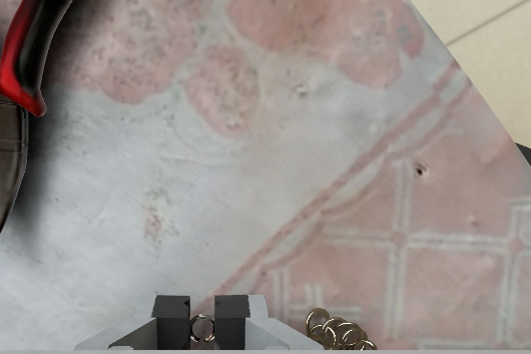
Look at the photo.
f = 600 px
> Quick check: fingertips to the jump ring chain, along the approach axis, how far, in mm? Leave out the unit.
5
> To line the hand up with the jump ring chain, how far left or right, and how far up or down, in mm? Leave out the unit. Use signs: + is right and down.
[43, 11]
